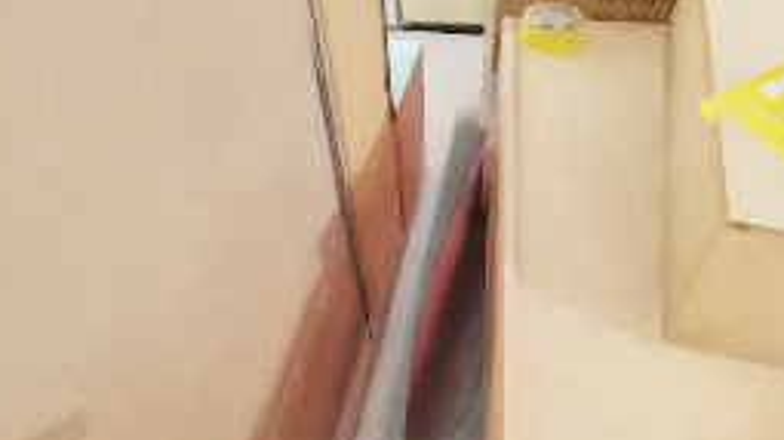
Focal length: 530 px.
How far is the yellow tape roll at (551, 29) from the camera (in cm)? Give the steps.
True size ≈ 10.9 cm
Edges: (522, 27), (583, 27)
Size in the image = 583 - 522 = 61 px
Distance = focal length × true size / size in the image = 530 × 10.9 / 61 = 94.7 cm
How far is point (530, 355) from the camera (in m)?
0.548
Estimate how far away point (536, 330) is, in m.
0.568
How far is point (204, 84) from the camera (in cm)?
48.9
